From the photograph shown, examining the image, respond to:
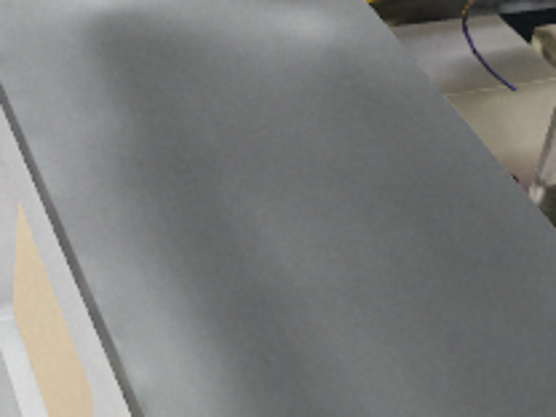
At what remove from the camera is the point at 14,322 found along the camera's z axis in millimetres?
575

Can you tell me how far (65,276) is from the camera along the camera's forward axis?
1.490 feet

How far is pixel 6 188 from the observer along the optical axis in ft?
1.781

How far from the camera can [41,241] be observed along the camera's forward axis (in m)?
0.480

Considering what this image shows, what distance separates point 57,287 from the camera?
46.6cm

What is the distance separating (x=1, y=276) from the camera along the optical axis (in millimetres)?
568

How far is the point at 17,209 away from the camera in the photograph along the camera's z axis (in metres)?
0.551

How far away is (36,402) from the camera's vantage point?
0.544m

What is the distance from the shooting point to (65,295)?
1.499ft
